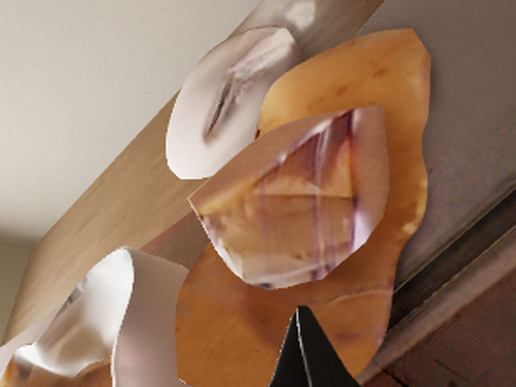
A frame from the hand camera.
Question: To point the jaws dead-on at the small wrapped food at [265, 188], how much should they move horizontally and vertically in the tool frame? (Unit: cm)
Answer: left: 1.5cm and down: 8.0cm

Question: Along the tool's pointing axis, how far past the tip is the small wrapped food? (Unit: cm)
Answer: 22.0cm

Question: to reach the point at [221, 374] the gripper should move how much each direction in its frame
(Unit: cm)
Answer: left: 4.2cm, down: 16.3cm and forward: 12.2cm

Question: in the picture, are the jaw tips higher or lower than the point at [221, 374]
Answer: higher

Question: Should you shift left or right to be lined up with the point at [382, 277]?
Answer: right

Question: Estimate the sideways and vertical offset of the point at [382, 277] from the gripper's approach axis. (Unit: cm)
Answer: right: 6.3cm and down: 10.3cm

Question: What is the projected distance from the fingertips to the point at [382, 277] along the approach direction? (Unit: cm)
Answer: 14.4cm

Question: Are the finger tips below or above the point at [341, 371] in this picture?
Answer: above

